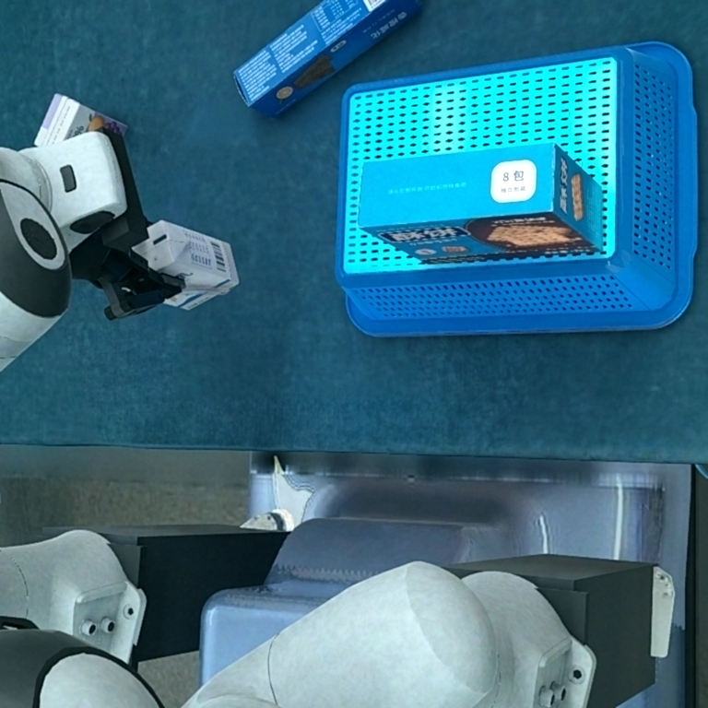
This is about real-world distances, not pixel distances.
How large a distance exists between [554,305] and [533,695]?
0.345m

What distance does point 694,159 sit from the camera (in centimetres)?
100.6

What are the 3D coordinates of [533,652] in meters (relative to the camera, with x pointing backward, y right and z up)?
(-0.938, 0.150, -0.250)

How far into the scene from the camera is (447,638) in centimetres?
67.7

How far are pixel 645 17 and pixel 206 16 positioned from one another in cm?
51.2

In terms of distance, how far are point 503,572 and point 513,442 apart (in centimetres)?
12.2

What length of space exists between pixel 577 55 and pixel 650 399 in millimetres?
312

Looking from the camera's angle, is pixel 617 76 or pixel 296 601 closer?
pixel 617 76

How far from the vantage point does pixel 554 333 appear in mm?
1058

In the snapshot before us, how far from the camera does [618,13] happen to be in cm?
106.9

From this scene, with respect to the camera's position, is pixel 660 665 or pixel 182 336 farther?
pixel 660 665

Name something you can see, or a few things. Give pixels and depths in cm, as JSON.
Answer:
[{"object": "blue cookie box", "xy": [473, 195], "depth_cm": 85.0}, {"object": "dark blue snack box", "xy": [340, 37], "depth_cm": 115.1}, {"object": "blue basket", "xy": [653, 300], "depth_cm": 99.5}]

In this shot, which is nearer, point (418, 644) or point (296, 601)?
point (418, 644)

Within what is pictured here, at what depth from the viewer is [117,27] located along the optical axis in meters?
1.358

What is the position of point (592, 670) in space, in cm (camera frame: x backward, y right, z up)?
(-99.3, 21.2, -28.1)

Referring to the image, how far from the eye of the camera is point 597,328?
1031 mm

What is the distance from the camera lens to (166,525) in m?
1.504

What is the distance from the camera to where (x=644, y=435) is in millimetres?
1008
